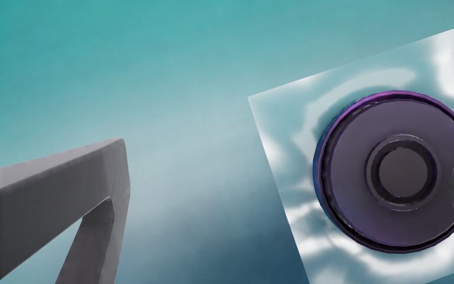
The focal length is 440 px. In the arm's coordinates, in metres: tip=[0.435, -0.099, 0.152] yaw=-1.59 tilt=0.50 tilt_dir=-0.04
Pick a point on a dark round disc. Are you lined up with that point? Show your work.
Dark round disc: at (402, 173)
Going straight down, the gripper lands at: (260, 155)
Offset right in the picture ≈ 0.050 m
Offset up in the picture ≈ -0.007 m
Picture right, in the arm's axes = (cos(yaw), sin(yaw)) = (cos(-1.59), sin(-1.59)) = (-0.019, -1.000)
Picture up, in the arm's axes = (-sin(yaw), cos(yaw)) = (1.000, -0.019)
Move = offset right × picture right + offset up × picture up = 0.050 × (-0.019, -1.000) + (-0.007) × (1.000, -0.019) = (-0.008, -0.050) m
Goal = tip + move = (0.435, -0.099) + (-0.008, -0.050) = (0.427, -0.149) m
Distance to move = √((-0.008)² + (-0.050)²) = 0.051 m
Lined up (within 0.02 m)? 0.051 ≥ 0.02, so no
